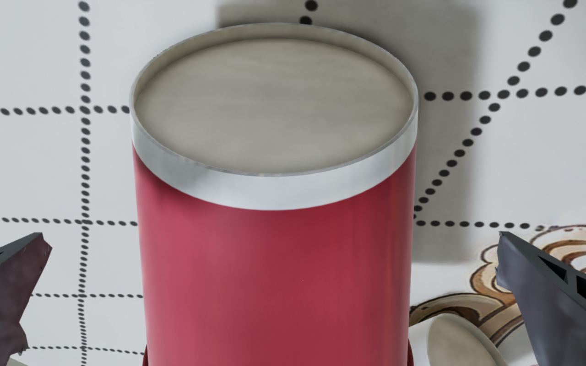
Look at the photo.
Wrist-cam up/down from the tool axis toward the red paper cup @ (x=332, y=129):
Up
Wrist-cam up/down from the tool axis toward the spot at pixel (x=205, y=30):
Up
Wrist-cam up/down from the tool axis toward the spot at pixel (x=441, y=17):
Up
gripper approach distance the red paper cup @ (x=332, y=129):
2.1 centimetres
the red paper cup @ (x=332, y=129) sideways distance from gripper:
Right 1.2 centimetres
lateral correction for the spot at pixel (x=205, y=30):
Left 2.0 centimetres
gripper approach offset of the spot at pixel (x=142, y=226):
2.2 centimetres
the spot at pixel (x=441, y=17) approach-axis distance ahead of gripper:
5.5 centimetres
